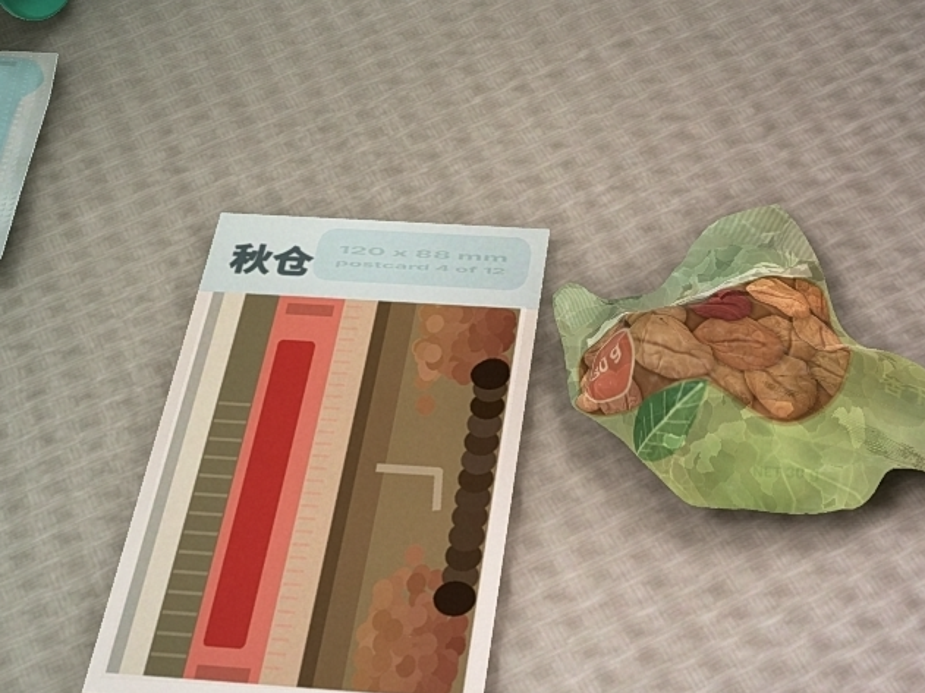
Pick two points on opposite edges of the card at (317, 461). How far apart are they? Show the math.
True size ≈ 9.2 cm
Endpoints: (155, 438), (512, 489)
Size in pixels = sqrt((512 - 155)^2 + (489 - 438)^2) = 361 px
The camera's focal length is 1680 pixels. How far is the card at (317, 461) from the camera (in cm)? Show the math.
Distance from the camera = focal length * true size / size in pixels = 1680 * 9.2 / 361 = 42.8 cm
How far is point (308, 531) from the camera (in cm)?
40.3
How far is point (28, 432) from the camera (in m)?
0.431
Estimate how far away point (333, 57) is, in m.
0.497
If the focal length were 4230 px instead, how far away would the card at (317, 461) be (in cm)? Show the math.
Distance from the camera = focal length * true size / size in pixels = 4230 * 9.2 / 361 = 107.8 cm
